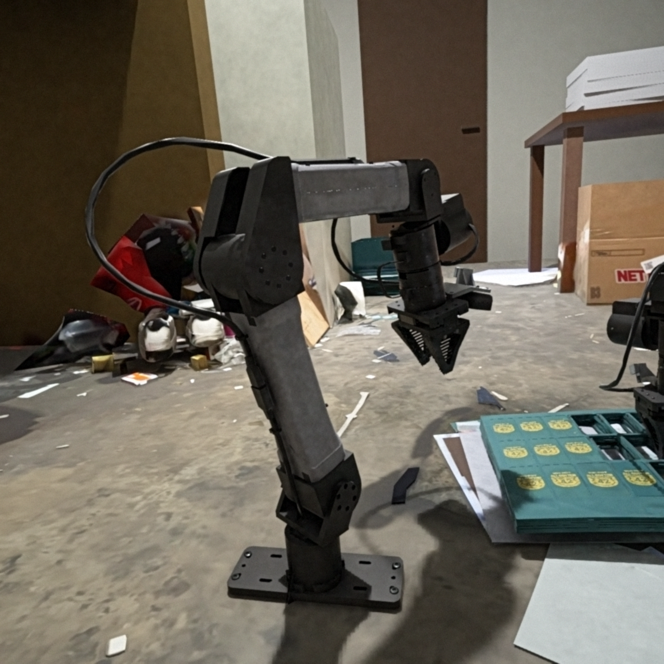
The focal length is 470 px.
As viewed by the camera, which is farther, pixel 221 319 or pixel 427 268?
pixel 427 268

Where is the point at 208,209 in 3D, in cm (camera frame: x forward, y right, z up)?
(44.4, -11.7, 11.7)

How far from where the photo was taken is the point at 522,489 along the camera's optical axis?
2.011ft

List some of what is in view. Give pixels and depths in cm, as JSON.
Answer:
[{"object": "teal die cut tray", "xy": [531, 511], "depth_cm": 56.8}, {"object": "navy scrap", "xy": [405, 482], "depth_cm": 72.5}]

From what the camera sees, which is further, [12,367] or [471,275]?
[12,367]

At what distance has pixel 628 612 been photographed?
0.47 meters

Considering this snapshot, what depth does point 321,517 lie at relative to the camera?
0.51 meters

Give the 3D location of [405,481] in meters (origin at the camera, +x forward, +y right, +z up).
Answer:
(0.727, 0.115, -0.233)

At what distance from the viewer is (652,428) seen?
2.226ft

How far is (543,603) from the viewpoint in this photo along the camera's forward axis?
19.16 inches

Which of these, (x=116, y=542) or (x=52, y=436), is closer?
(x=116, y=542)

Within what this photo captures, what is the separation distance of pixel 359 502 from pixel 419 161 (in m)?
0.48

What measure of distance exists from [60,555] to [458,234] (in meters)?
0.68

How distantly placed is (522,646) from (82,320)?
4.961 feet

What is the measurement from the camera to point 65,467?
0.87 metres

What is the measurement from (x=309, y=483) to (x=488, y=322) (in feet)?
4.56

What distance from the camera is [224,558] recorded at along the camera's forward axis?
1.947ft

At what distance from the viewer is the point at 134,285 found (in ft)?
1.16
